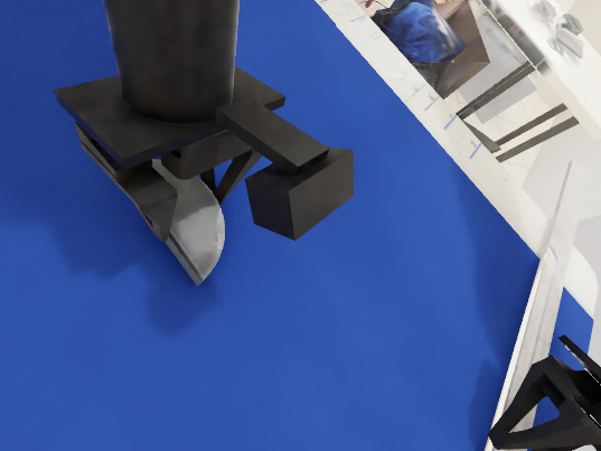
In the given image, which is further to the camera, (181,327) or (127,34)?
(181,327)

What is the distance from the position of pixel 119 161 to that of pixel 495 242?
0.44 meters

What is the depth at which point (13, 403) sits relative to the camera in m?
0.15

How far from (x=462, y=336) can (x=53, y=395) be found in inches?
13.96

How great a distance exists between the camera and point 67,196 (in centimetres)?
20.4

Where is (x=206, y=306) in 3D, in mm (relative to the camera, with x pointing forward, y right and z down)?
(226, -72, 60)

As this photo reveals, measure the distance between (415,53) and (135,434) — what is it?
1.67 metres

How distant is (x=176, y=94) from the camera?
5.29 inches

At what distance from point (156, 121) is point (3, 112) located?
0.530 ft

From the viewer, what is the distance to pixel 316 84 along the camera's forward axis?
37.4 cm

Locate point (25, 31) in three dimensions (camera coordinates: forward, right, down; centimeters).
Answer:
(22.9, -22.5, -15.8)

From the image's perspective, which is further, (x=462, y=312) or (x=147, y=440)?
(x=462, y=312)

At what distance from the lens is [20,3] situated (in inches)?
9.25

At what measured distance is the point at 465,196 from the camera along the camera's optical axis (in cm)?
43.3

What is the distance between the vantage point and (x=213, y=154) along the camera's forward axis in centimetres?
16.7

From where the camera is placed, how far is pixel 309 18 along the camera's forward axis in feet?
1.36

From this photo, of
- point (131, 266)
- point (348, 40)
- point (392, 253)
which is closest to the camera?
point (131, 266)
